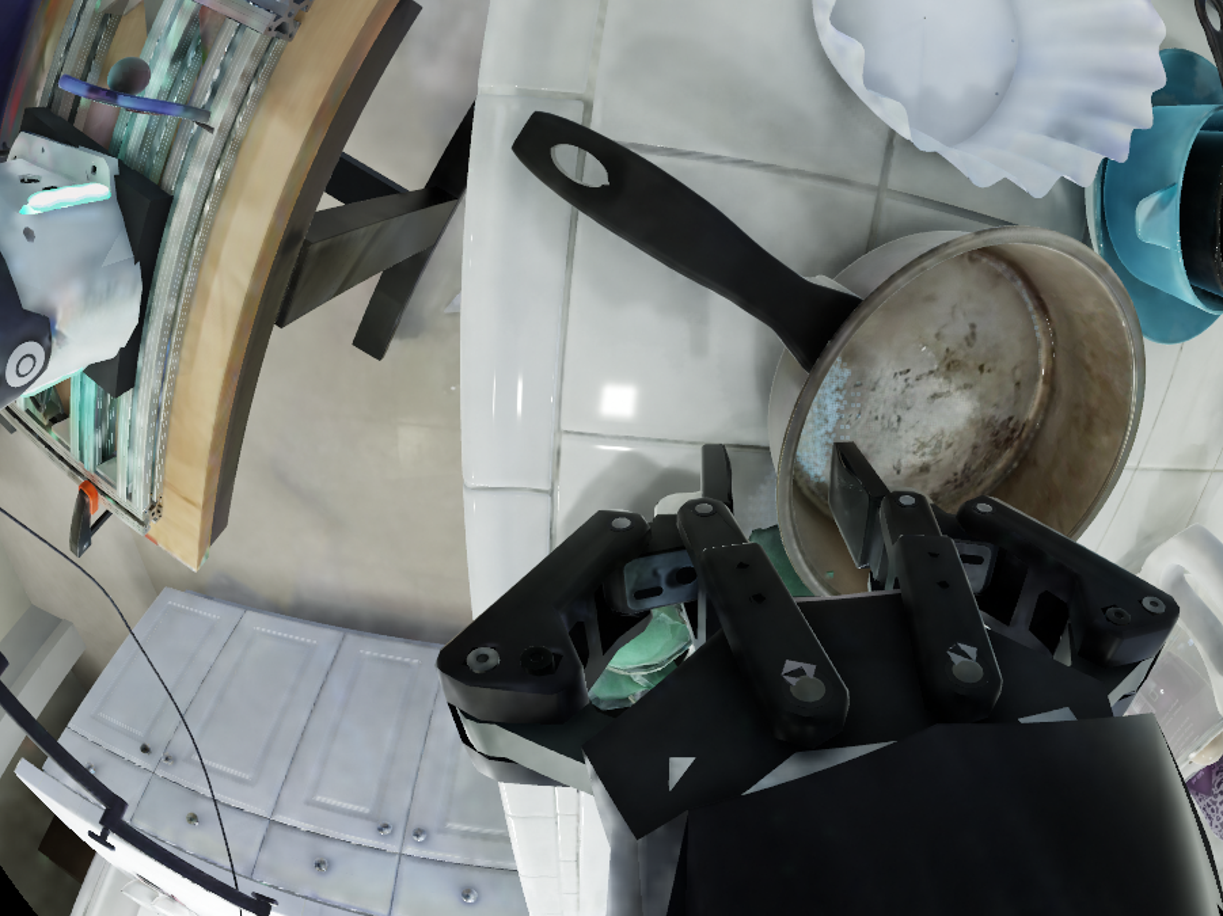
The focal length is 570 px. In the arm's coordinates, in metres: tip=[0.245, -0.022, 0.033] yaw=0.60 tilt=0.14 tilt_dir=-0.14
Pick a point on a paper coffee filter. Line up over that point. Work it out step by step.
Paper coffee filter: at (1036, 37)
Spot straight below the gripper: (739, 395)
Gap right in the image ≈ 0.119 m
Gap up in the image ≈ 0.153 m
Image right, in the arm's axes = (cos(yaw), sin(yaw)) = (cos(0.60), sin(0.60)) = (0.825, 0.565)
Image up, in the arm's axes = (-sin(yaw), cos(yaw)) = (-0.565, 0.825)
Move = gap right × image right + gap up × image up = 0.119 × (0.825, 0.565) + 0.153 × (-0.565, 0.825) = (0.012, 0.193) m
Goal = tip + move = (0.245, -0.022) + (0.012, 0.193) = (0.257, 0.171) m
Distance to move = √(0.012² + 0.193²) = 0.193 m
Lined up before the move (within 0.02 m)? 0.193 ≥ 0.02, so no
